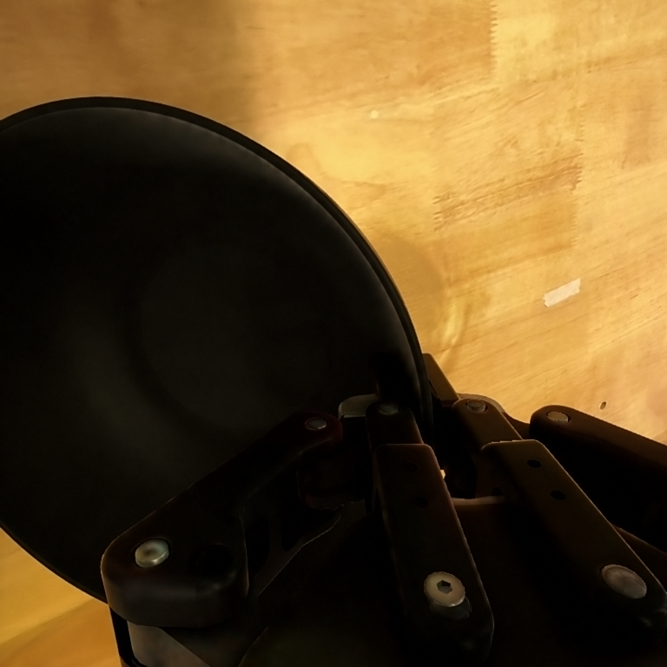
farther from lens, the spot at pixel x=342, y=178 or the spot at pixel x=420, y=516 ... spot at pixel x=342, y=178
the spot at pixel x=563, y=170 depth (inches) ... 13.8
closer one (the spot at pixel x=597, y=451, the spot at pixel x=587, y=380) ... spot at pixel x=597, y=451
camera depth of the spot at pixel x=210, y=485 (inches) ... 3.6
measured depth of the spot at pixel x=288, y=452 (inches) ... 4.0
